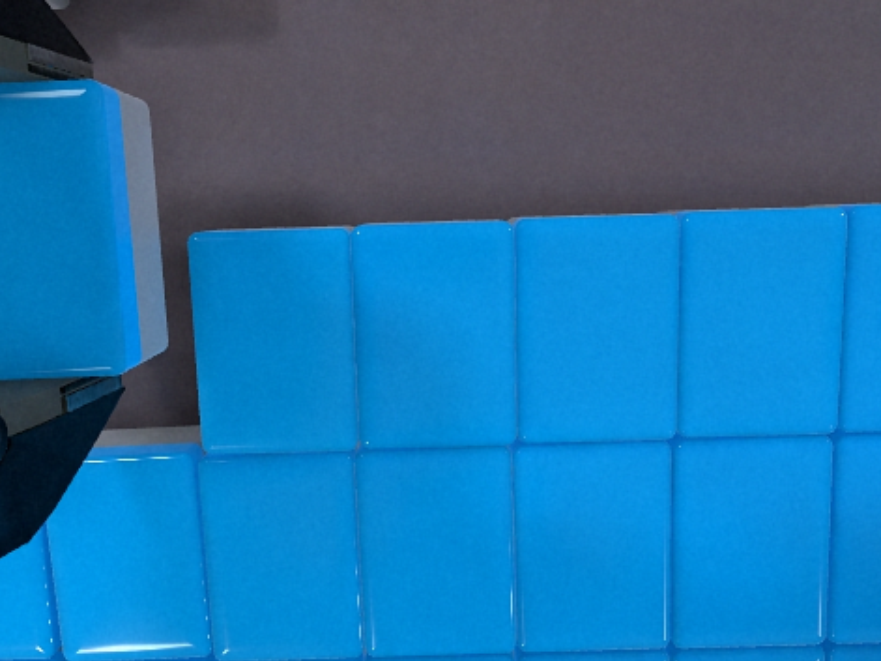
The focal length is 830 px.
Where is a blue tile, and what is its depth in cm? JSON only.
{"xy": [32, 261], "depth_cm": 14.5}
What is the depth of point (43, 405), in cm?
13.7
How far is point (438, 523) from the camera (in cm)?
19.4
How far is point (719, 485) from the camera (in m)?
0.19
